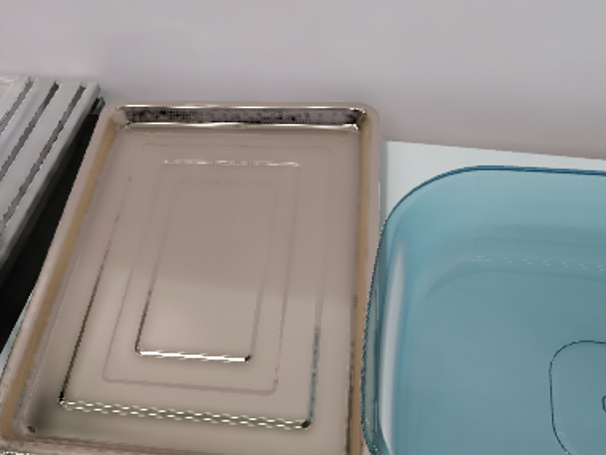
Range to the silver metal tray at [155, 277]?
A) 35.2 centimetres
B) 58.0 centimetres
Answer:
B
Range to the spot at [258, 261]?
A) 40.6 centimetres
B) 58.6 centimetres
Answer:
B
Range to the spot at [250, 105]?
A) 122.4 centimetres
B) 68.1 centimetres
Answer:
B
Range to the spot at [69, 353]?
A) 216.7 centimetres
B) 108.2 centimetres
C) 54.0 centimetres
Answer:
C
